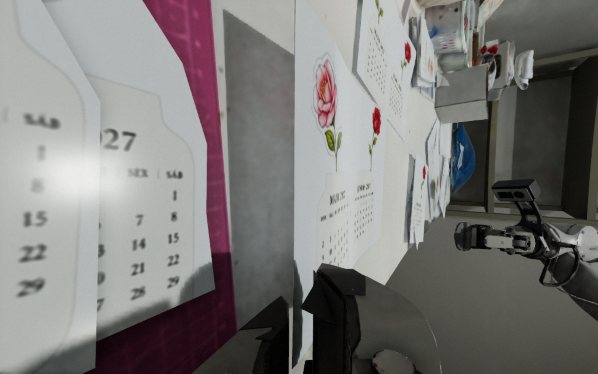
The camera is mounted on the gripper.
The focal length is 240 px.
Give me the direct distance from the white sheet near (332, 211) to the surface at (155, 174). Answer: 85 millimetres
the surface at (121, 58) further from lens than the white sheet near (332, 211)
Return a boolean. Answer: False
Where along the depth axis is the surface at (172, 157), counting from the camera? Answer: 73 millimetres
how far away is the surface at (172, 157) from the surface at (121, 58) Answer: 28 millimetres
Depth reading at the surface at (155, 174)? Answer: 69 millimetres
Depth reading at the surface at (200, 30)? Answer: 87 millimetres
What's the depth to the surface at (204, 152)? Answer: 82 millimetres
Tell me the distance from the viewpoint to the surface at (214, 120). Answer: 93 millimetres
